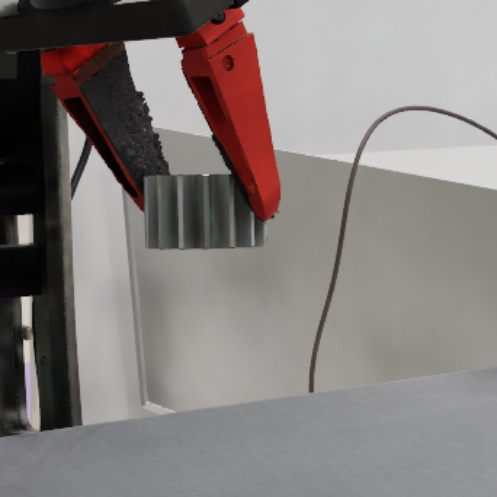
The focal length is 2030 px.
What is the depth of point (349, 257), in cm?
251.9
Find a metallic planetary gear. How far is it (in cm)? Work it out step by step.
Pixel: (185, 217)
Edges: (143, 212), (252, 212)
Size in pixels = 252 - 143 = 109 px
True size ≈ 3.8 cm
Depth = focal length * true size / size in pixels = 2030 * 3.8 / 109 = 70.8 cm
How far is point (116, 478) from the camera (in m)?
0.846
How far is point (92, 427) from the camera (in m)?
0.924
